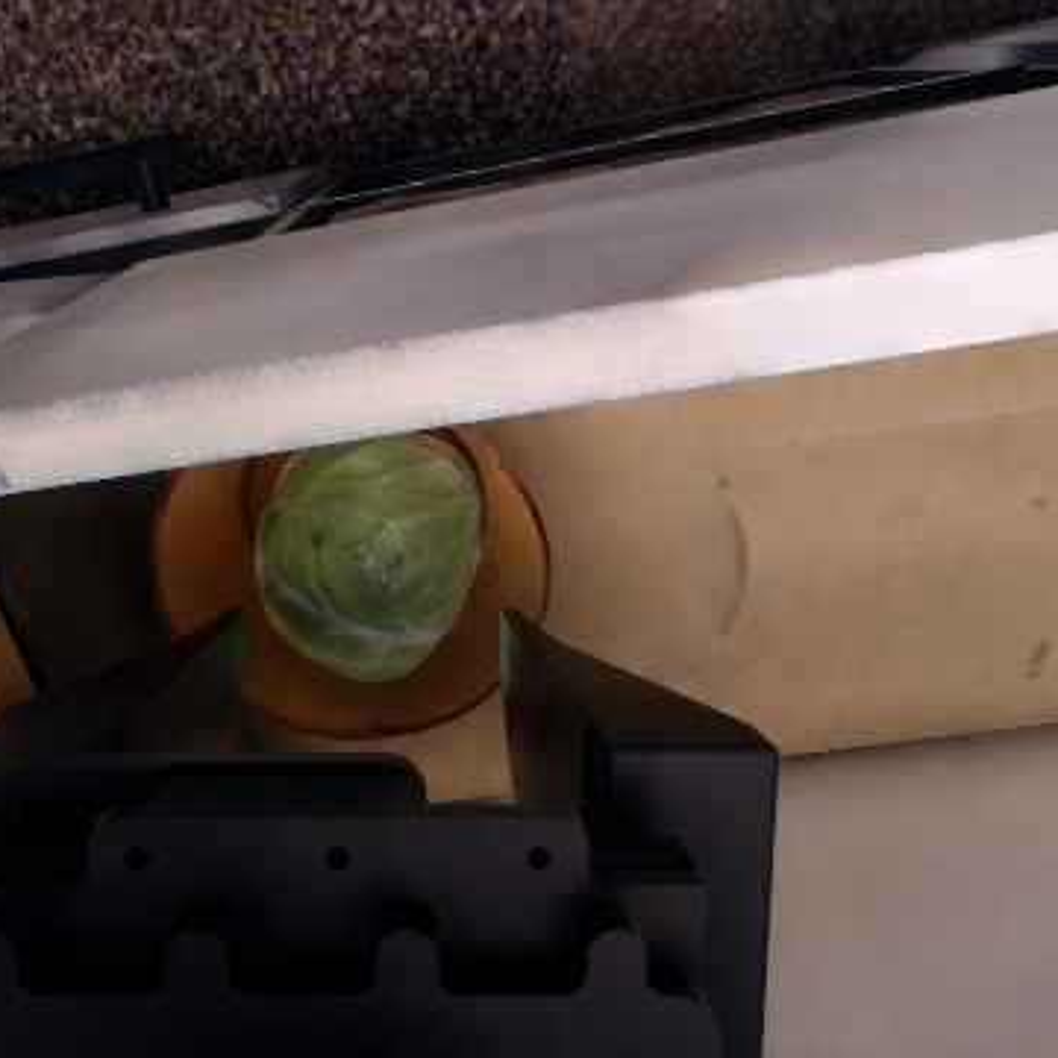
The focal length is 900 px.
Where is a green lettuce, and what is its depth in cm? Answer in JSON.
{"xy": [409, 530], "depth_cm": 17.9}
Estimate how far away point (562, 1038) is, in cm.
8.6
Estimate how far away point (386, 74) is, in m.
0.571
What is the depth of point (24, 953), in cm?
8.7
